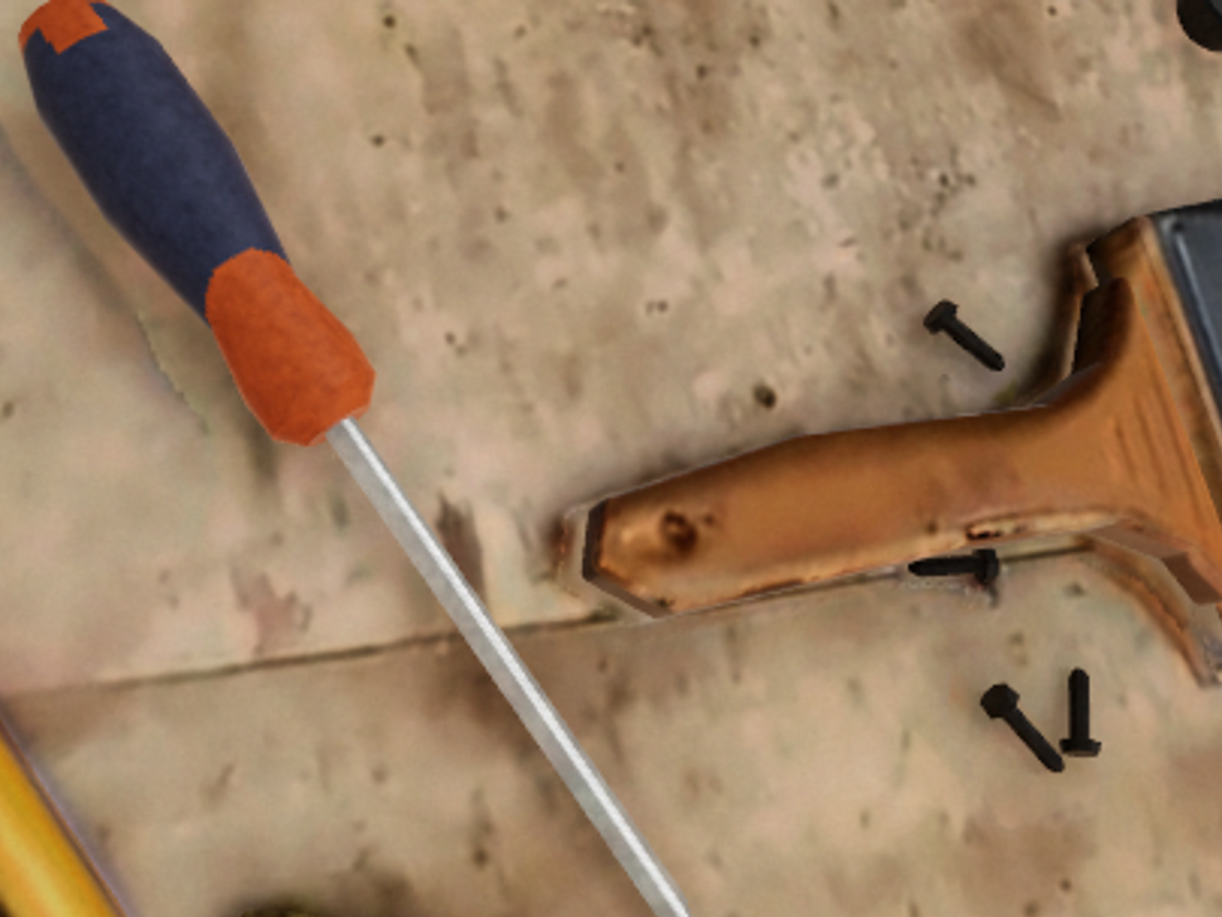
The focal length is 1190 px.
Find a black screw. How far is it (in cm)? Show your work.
Pixel: (1000, 704)
Edge pixels: (990, 688), (1053, 772)
Apparent size = √((1053 − 990)² + (772 − 688)²) = 105 px
Real size ≈ 2.1 cm
Depth = focal length × real size ÷ apparent size = 1190 × 2.1 ÷ 105 = 23.8 cm
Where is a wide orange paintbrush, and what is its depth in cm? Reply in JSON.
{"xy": [1202, 336], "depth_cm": 24.6}
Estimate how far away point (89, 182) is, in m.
0.215
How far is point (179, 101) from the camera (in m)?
0.215
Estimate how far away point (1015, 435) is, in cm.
23.5
